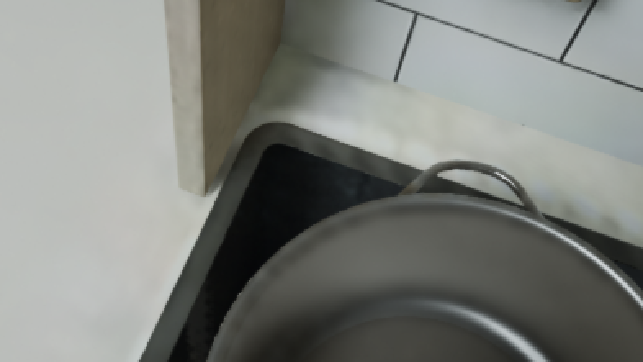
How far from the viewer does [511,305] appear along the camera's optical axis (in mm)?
249

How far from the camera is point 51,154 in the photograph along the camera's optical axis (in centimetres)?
27.5

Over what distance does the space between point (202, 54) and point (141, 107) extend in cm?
8.6

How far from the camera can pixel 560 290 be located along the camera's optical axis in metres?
0.230

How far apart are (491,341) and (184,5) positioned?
0.137 metres

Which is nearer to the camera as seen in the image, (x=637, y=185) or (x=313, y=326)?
(x=313, y=326)

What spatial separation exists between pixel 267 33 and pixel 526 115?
97 mm

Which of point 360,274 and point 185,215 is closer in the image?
point 360,274

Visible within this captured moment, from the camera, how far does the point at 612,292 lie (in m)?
0.214

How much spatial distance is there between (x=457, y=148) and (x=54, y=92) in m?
0.142

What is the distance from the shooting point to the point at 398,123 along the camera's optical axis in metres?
0.296

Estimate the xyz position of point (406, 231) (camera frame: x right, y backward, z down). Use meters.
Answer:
(0.023, -0.227, 0.014)

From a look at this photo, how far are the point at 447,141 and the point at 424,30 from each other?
42 millimetres

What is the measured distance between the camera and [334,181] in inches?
10.90

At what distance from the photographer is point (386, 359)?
0.248m

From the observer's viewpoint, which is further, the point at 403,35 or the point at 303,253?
the point at 403,35

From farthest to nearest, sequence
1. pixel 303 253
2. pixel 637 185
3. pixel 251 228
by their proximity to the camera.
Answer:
pixel 637 185, pixel 251 228, pixel 303 253

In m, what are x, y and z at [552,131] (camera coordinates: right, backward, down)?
(0.084, -0.300, -0.018)

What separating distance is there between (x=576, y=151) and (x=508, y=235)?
0.090 meters

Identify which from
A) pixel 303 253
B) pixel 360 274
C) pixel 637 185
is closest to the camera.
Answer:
pixel 303 253

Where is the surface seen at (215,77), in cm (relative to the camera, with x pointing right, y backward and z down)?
(-2.9, -22.9, -2.9)

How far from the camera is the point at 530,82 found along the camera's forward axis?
11.11 inches

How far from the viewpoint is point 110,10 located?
12.09 inches
